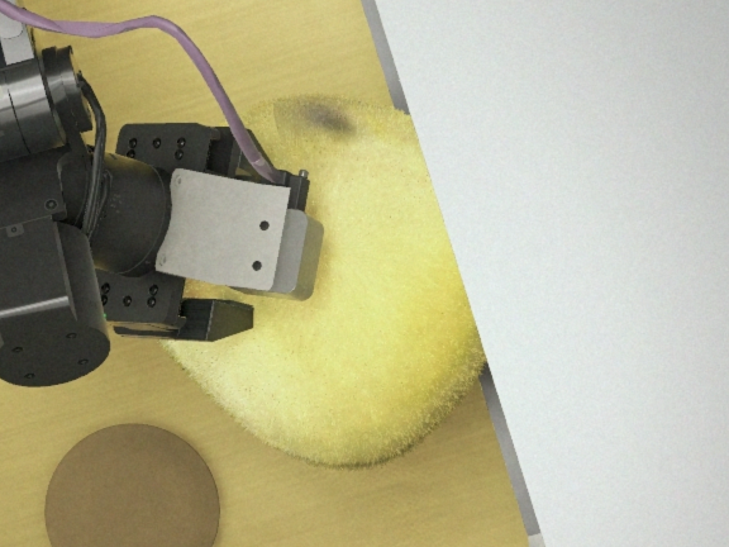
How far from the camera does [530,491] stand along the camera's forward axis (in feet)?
4.08

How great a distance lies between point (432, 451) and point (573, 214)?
94.7 cm

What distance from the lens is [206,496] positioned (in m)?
2.19

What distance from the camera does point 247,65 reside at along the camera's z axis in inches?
86.96

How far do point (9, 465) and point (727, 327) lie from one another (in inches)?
39.81

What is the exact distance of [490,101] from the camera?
49.36 inches

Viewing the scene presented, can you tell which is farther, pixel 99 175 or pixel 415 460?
pixel 415 460

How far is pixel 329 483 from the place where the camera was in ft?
7.18

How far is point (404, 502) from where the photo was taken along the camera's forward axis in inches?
86.08

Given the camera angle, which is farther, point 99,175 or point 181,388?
point 181,388

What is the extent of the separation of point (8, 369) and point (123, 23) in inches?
7.23

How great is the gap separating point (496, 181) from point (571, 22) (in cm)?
5.9

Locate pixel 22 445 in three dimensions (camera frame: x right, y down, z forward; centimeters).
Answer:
(-20.0, 10.0, 219.8)

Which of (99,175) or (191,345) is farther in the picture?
(191,345)

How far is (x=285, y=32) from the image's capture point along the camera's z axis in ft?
7.25

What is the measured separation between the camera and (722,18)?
1.25 meters

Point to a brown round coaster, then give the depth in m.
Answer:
(99,510), 2.189 m

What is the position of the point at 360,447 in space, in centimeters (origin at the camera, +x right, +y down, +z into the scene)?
(-0.2, 9.0, 194.4)
